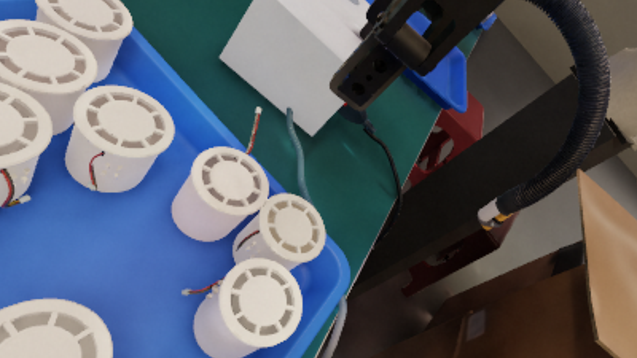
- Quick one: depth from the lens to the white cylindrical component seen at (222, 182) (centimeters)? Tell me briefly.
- Maybe 29.9 centimeters.
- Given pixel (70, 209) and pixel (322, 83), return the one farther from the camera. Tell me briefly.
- Pixel (322, 83).
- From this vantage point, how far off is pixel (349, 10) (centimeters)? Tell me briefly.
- Around 45.7 centimeters.
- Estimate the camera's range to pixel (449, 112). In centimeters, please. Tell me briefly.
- About 145.9 centimeters.
